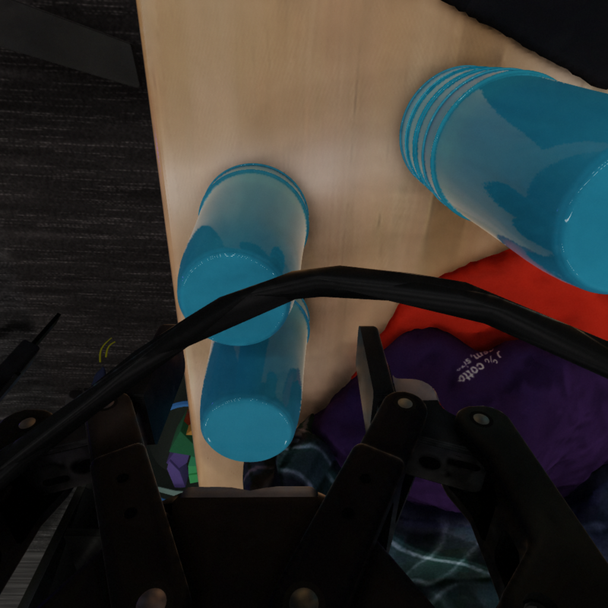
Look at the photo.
dist the light blue cup at pixel x=411, y=105 to the spot at x=495, y=354?
a) 123 millimeters
b) 173 millimeters
c) 62 millimeters
d) 88 millimeters
Answer:
b
Note to self: check how much farther the spot at x=487, y=576 is from the camera than the spot at x=282, y=487.
a) 210 millimeters
b) 98 millimeters
c) 46 millimeters
d) 21 millimeters
Answer:
a
distance camera the light blue cup at pixel x=411, y=105
a) 262 millimeters
b) 2420 millimeters
c) 550 millimeters
d) 1154 millimeters
Answer:
a
Could you work out the distance between the spot at x=584, y=254 and the spot at x=145, y=537?
a) 236 millimeters
b) 400 millimeters
c) 139 millimeters
Answer:
c
Compared with the spot at x=145, y=537, is the spot at x=495, y=354 closer to the camera?
a) Yes
b) No
Answer:
b
